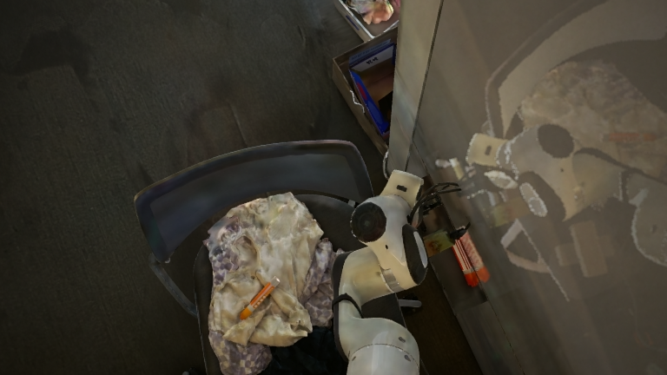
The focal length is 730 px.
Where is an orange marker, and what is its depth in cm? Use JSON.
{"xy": [261, 297], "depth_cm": 170.3}
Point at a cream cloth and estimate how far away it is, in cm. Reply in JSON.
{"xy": [293, 240], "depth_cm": 176.4}
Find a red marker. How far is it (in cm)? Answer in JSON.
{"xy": [463, 264], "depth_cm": 160.4}
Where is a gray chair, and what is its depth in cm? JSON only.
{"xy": [217, 185], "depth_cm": 149.1}
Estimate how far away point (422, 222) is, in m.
1.620
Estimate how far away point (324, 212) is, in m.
1.812
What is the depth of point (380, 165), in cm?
257.2
